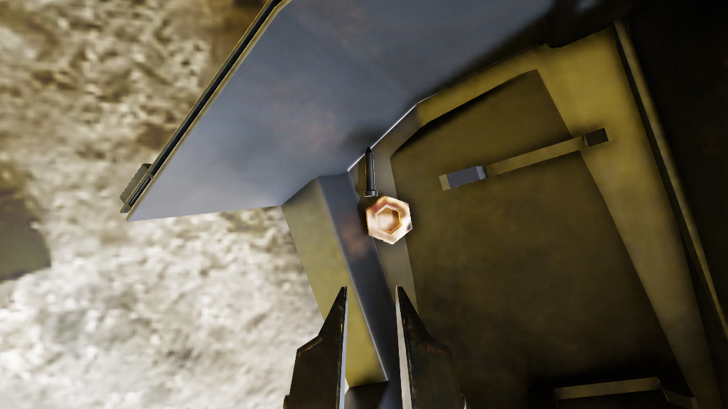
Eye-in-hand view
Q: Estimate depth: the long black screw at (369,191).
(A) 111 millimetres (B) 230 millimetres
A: (B) 230 millimetres
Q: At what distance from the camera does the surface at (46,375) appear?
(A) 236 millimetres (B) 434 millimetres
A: (A) 236 millimetres
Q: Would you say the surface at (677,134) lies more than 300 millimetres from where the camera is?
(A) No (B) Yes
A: (A) No
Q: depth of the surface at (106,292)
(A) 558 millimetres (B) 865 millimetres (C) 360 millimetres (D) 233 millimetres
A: (D) 233 millimetres
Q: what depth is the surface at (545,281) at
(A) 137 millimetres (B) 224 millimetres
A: (B) 224 millimetres
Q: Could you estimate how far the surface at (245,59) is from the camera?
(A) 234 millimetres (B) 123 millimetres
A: (B) 123 millimetres
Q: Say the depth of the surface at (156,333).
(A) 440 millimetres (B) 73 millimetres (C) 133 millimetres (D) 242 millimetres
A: (D) 242 millimetres
